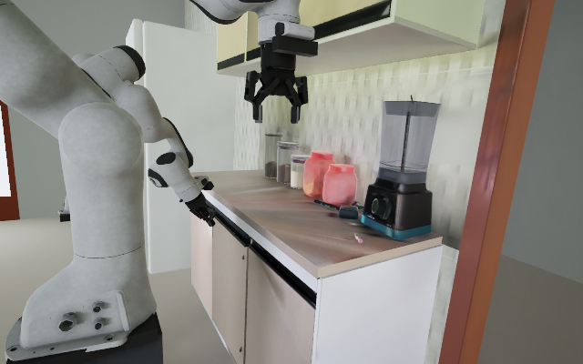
Query: Tell me which of the closed light wood cabinet door at x=271, y=332 and the blender jug at x=406, y=136 sits nearer to the lens.
Result: the blender jug
Query: Compare the depth of the small red plastic jar at x=342, y=193 and the black blender at x=382, y=208; which is closer to the camera?
Result: the black blender
Query: Depth-wise, the point at x=217, y=217 or the point at x=166, y=82: which comes first?
Result: the point at x=217, y=217
Query: Nearer to camera: the point at x=173, y=31, or the point at x=16, y=350?
Result: the point at x=16, y=350
